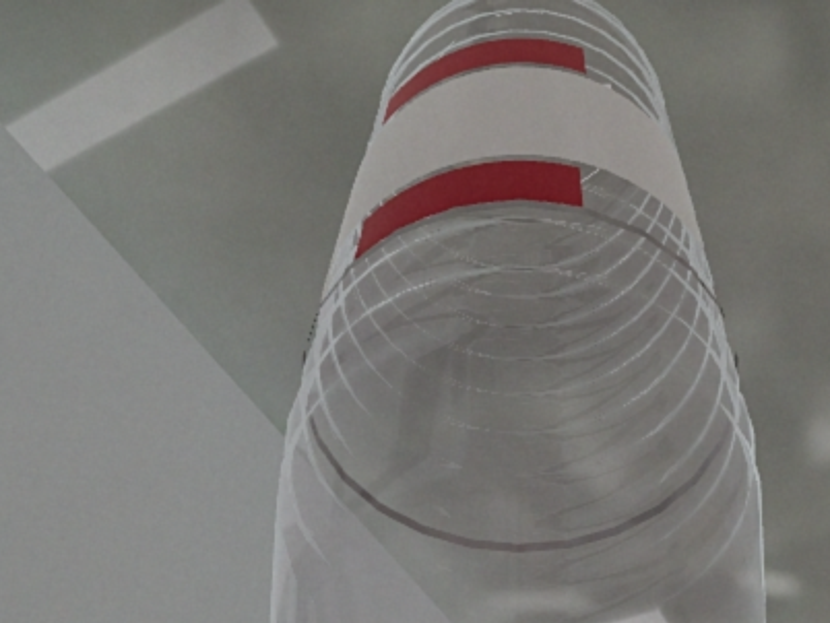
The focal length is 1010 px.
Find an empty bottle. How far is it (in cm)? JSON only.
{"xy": [546, 588], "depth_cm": 9.2}
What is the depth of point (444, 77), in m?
0.174
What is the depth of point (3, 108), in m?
0.252
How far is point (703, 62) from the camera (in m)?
0.240
